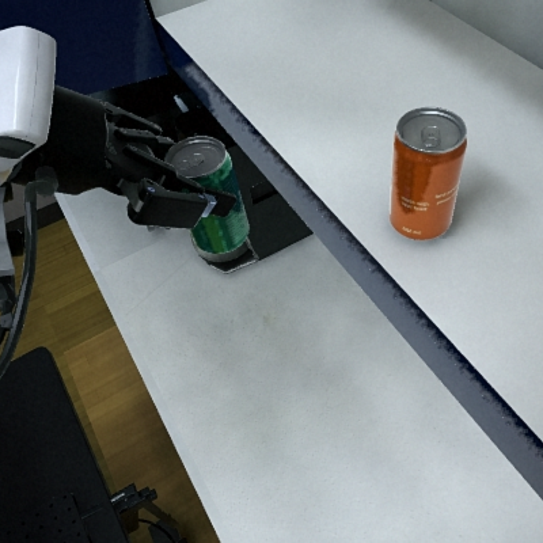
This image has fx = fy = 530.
Question: Longest side of the orange can at (412, 197) — how long?
Answer: 112 mm.

Question: Depth to the orange can at (412, 197), please.
Answer: 429 mm.

Question: What does the orange can at (412, 197) measure across?
Answer: 55 mm.

